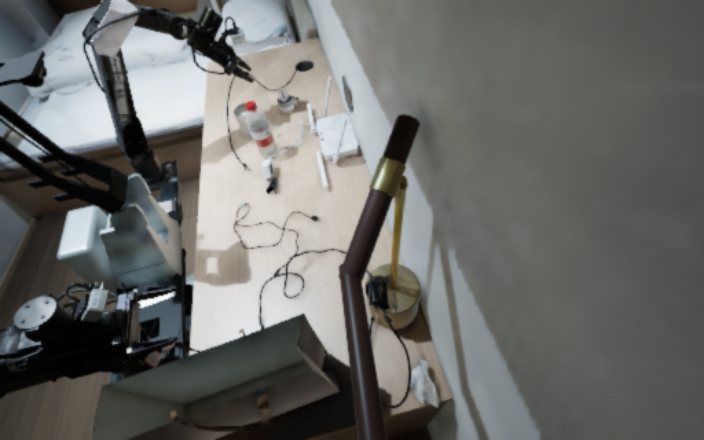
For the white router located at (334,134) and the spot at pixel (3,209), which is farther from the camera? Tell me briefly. the spot at pixel (3,209)
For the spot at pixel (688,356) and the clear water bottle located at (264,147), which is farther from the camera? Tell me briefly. the clear water bottle located at (264,147)
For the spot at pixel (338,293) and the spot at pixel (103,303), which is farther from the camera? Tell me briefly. the spot at pixel (338,293)
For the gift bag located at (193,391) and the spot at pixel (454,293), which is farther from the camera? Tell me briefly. the gift bag located at (193,391)
